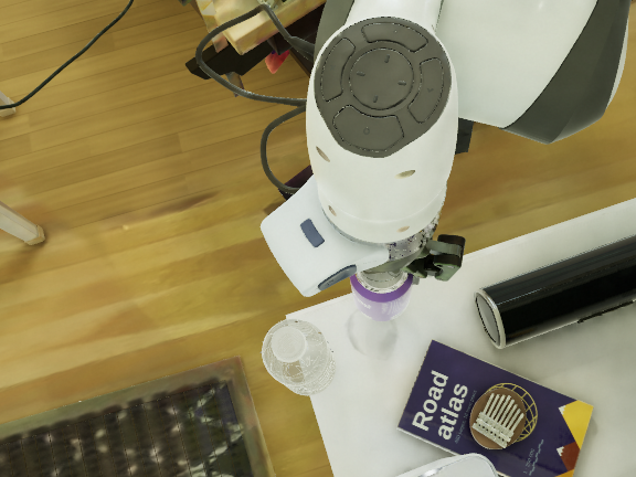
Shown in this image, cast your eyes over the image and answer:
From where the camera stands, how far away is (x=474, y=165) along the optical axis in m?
1.528

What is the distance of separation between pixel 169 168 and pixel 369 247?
124.6 centimetres

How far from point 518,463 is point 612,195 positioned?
982 mm

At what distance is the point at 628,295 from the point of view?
0.691 meters

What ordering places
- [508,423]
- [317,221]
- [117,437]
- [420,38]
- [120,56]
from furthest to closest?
[120,56] > [117,437] > [508,423] > [317,221] > [420,38]

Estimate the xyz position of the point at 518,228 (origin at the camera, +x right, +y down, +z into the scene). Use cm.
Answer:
(46.3, -2.4, 147.0)

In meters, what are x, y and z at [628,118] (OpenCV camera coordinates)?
(0.752, -0.290, 1.525)

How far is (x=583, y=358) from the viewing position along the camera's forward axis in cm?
73.4

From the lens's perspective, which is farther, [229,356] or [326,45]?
[229,356]

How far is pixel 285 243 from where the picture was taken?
1.491ft

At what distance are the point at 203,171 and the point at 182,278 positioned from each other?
269 millimetres

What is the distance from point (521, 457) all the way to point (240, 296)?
2.962ft

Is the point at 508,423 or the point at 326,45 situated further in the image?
the point at 508,423

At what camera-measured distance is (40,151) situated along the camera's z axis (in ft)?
5.418

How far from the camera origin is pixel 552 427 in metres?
0.688

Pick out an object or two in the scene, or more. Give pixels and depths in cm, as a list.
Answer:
- black soundbar [603, 268]: 68.2 cm
- clear plastic water bottle [314, 381]: 64.2 cm

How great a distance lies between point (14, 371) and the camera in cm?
148.5

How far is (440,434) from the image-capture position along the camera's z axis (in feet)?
2.289
